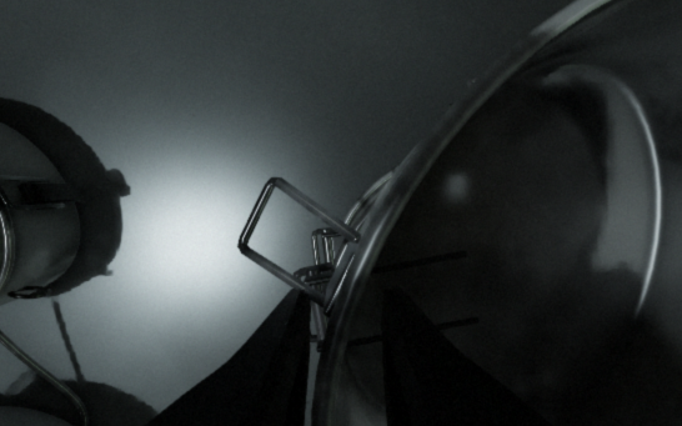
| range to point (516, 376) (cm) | 13.3 |
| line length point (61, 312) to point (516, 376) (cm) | 32.3 |
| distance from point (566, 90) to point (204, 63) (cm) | 24.4 |
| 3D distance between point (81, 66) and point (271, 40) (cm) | 14.7 |
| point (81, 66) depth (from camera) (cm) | 26.1 |
